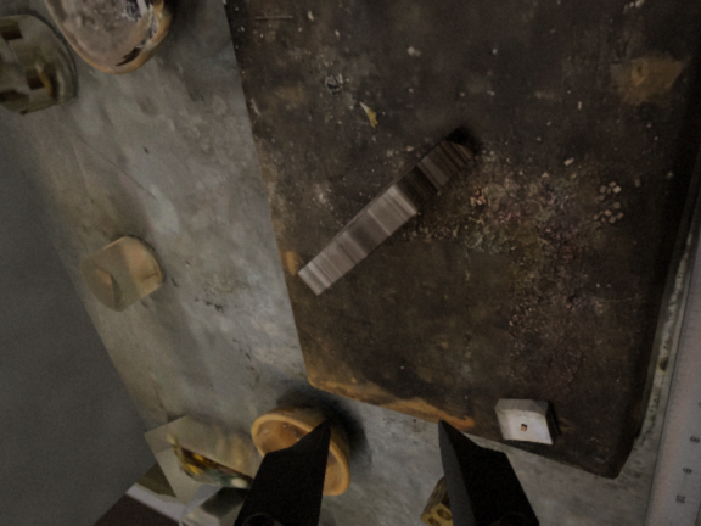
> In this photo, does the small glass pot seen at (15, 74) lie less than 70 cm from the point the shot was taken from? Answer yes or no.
Yes.
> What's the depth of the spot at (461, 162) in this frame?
Approx. 20.6 cm.
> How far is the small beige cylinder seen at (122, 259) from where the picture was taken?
Approx. 42.3 cm.
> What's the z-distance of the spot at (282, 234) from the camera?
Approx. 30.8 cm.
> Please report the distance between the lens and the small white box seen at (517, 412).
Approx. 27.1 cm.
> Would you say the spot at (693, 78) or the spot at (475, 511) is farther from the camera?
The spot at (693, 78).
